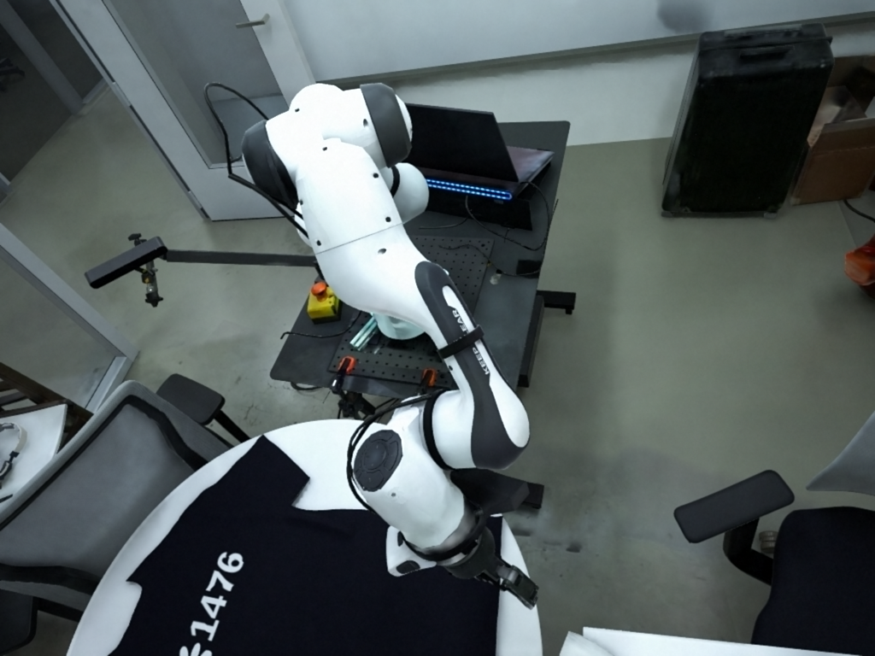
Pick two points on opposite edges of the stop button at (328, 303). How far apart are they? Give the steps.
Actual size ≈ 8.6 cm
Endpoints: (308, 303), (342, 303)
Size in the image = 342 − 308 = 34 px
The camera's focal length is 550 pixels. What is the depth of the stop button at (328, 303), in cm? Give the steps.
Distance = focal length × actual size ÷ size in the image = 550 × 8.6 ÷ 34 = 139.1 cm
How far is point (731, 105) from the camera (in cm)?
200.3
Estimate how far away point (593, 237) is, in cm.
246.5
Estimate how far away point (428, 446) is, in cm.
65.7
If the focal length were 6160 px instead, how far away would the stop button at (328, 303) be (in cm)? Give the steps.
Distance = focal length × actual size ÷ size in the image = 6160 × 8.6 ÷ 34 = 1558.1 cm
